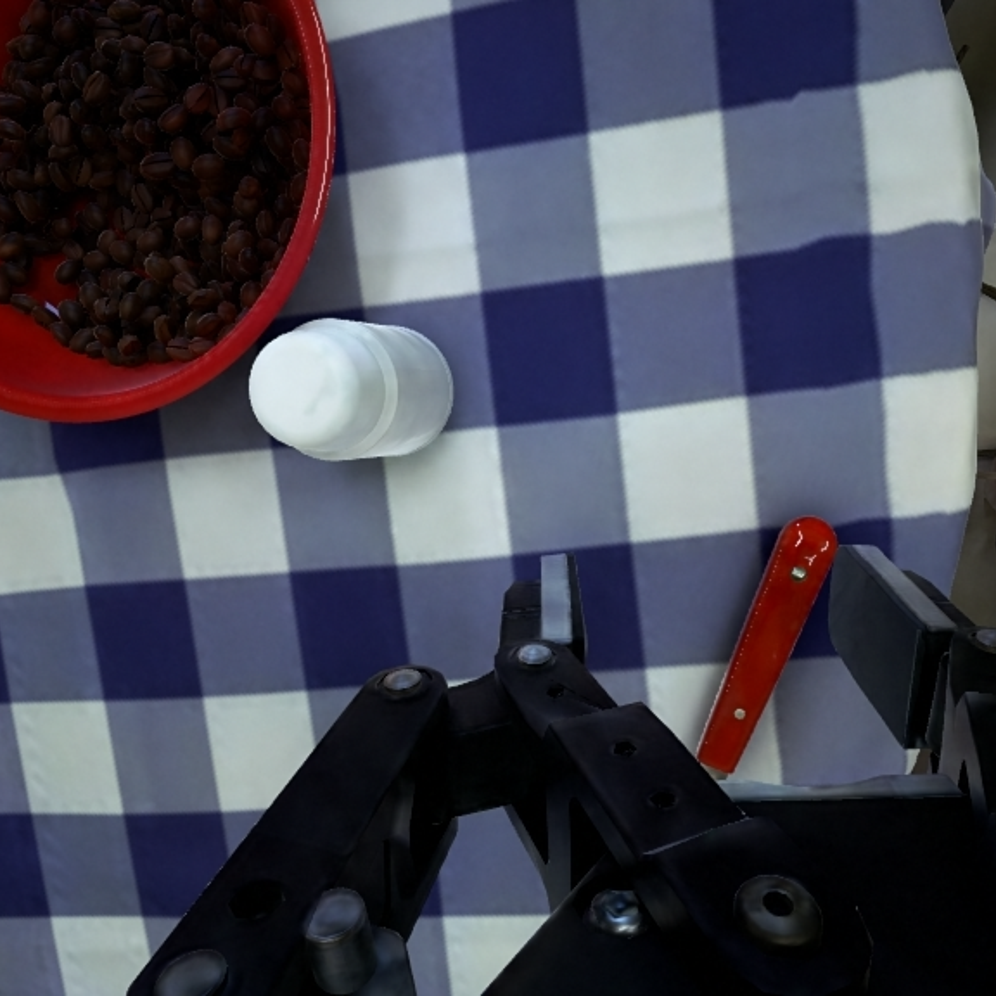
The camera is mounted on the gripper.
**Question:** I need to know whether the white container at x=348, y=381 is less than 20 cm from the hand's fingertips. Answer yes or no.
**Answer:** yes

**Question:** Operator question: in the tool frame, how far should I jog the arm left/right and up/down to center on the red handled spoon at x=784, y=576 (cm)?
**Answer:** 4.2 cm to the right and 3.6 cm down

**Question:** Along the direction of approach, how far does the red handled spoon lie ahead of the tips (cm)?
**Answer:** approximately 8.1 cm

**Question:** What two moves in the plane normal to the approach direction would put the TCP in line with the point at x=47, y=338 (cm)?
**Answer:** 19.6 cm to the left and 3.0 cm up

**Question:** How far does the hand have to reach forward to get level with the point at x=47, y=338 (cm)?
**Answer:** approximately 12.5 cm

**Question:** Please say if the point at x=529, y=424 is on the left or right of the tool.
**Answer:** left

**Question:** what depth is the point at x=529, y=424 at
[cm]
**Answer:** approximately 27.8 cm

